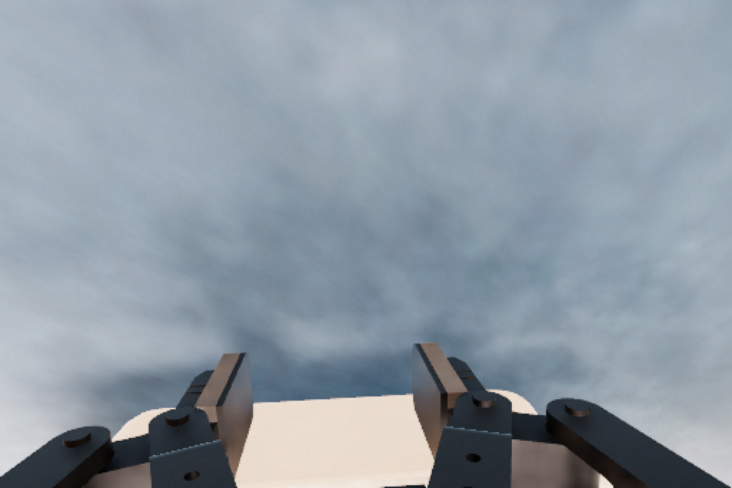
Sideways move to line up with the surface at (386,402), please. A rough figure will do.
right 2 cm
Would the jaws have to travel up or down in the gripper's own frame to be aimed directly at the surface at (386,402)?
down
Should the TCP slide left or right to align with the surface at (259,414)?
left
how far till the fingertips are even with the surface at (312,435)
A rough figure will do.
approximately 1 cm
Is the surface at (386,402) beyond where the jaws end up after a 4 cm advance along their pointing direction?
no
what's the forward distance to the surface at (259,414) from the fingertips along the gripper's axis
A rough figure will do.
approximately 2 cm
